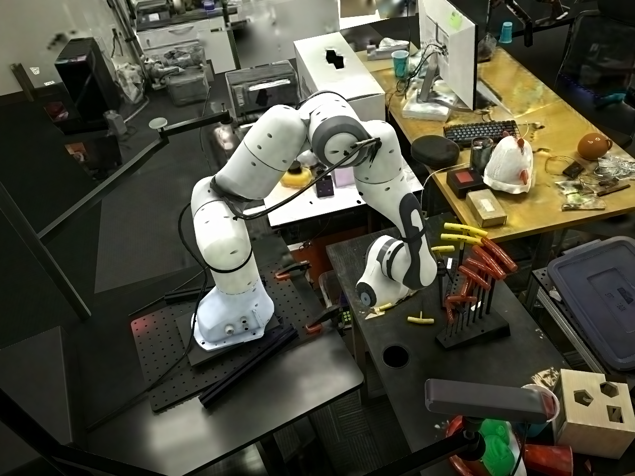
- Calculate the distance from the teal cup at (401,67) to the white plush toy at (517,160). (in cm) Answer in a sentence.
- The distance from the teal cup at (401,67) to the white plush toy at (517,160) is 111 centimeters.
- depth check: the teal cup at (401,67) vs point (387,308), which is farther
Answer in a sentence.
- In this photo, of the teal cup at (401,67) and point (387,308), the more distant one is the teal cup at (401,67).
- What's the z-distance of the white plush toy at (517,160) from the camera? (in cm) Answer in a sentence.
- The distance between the lens and the white plush toy at (517,160) is 173 centimeters.
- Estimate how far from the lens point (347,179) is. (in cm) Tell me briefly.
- Looking through the camera, point (347,179) is about 216 centimeters away.
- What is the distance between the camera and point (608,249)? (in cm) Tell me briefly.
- Point (608,249) is at a depth of 141 centimeters.
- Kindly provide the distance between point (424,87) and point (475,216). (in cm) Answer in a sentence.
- The segment joining point (424,87) and point (475,216) has a length of 85 centimeters.
